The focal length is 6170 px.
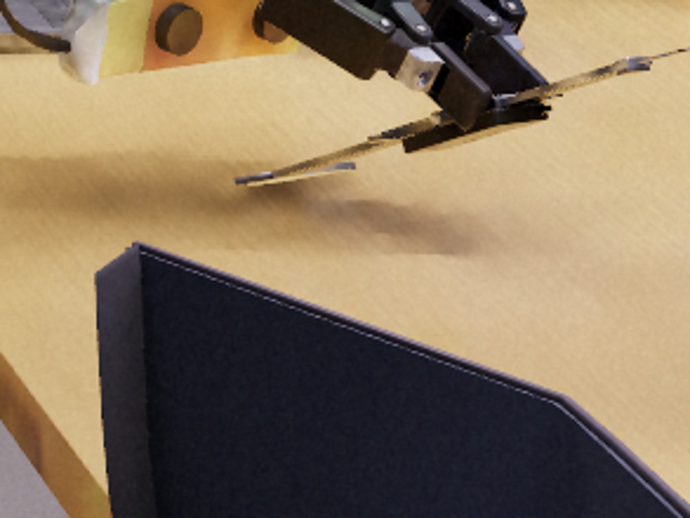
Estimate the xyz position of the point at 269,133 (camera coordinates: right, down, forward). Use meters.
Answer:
(-0.036, -0.060, 2.943)

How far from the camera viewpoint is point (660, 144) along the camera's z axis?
116.01 inches

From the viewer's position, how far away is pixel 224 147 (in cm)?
290.5

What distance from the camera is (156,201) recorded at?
2.77 m

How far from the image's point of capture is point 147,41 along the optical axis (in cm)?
279.3

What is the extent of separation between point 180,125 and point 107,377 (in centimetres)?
129.4

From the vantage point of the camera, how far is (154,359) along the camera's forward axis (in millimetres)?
1661

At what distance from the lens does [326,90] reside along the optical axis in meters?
3.06

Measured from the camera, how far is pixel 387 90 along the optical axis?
120.63 inches

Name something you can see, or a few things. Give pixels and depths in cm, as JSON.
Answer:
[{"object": "silver caliper", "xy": [441, 130], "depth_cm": 271.0}]

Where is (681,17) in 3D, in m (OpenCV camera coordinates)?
(0.181, -0.130, 3.307)

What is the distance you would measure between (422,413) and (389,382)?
1.8 cm

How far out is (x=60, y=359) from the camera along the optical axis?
8.061 ft

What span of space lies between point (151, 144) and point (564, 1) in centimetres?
49.7
